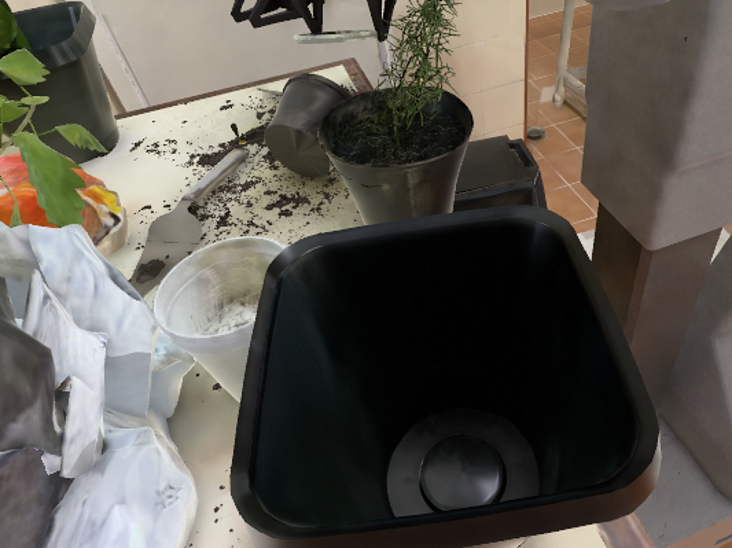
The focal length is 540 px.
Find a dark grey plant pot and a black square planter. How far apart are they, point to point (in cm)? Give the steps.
Dark grey plant pot: pixel (394, 140), depth ≈ 49.3 cm
Black square planter: pixel (485, 350), depth ≈ 34.6 cm
Offset across the image ≈ 18.4 cm
Depth offset = 49.3 - 34.6 = 14.7 cm
Distance = √(offset across the image² + depth offset²) = √(18.4² + 14.7²) = 23.6 cm
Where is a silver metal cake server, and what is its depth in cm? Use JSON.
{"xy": [175, 236], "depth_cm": 55.7}
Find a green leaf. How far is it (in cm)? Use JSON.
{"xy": [81, 136], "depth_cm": 42.0}
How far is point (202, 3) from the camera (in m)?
1.273
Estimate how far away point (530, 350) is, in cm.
32.9
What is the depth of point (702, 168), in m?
0.577
